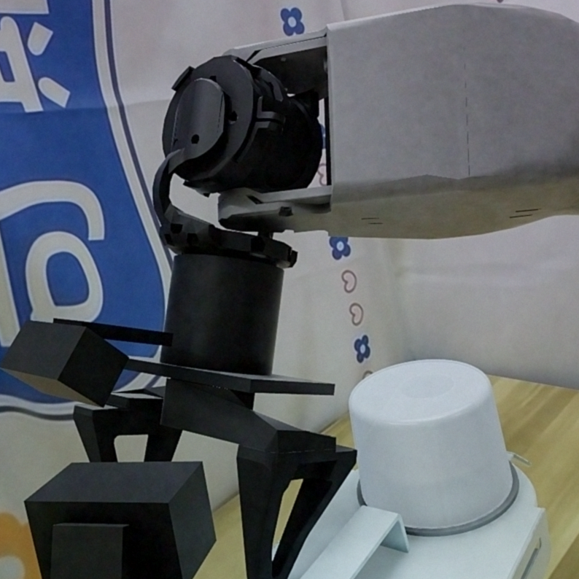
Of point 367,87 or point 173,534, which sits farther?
point 367,87

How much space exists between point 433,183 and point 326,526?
0.603ft

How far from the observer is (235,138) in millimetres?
290

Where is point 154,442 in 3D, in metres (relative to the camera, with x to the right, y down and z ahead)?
(-0.077, 0.088, 0.358)

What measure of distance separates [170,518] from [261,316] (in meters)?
0.156

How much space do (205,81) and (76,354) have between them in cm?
14.5

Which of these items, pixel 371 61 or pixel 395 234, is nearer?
pixel 371 61

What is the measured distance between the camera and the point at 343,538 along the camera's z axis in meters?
0.283

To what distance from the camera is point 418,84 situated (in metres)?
0.285

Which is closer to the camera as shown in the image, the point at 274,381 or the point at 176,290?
the point at 274,381

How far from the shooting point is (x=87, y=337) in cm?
23.1

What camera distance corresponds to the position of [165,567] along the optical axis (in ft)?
0.508

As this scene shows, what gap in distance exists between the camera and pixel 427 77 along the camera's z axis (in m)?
0.285

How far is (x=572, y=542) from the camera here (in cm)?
50.4

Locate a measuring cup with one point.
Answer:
(456,453)

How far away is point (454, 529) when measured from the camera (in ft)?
0.995

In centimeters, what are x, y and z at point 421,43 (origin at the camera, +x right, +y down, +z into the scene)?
(6.0, -11.2, 28.9)
